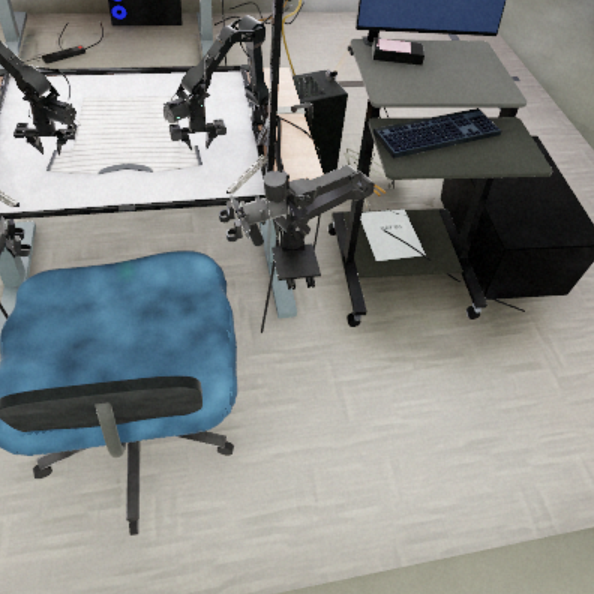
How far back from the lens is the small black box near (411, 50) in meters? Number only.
2.25
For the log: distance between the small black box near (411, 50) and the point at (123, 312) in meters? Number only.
1.40
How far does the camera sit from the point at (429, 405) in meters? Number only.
2.41
